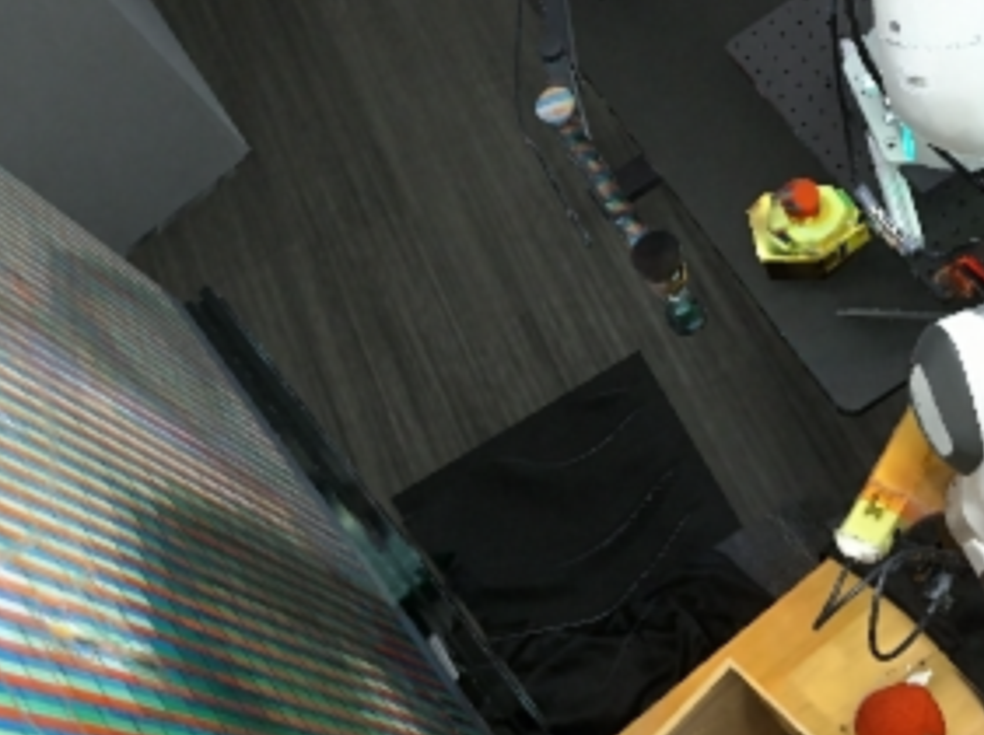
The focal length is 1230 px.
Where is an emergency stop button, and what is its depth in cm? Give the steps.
Location: (803, 215)
Edges: (759, 255), (857, 206)
Apparent size = √((857 − 759)² + (255 − 206)²) = 110 px
Physical size ≈ 11.7 cm
Depth = focal length × physical size / apparent size = 1230 × 11.7 / 110 = 130.8 cm
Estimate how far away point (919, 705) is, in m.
1.153
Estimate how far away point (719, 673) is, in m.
0.956
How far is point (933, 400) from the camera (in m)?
0.874
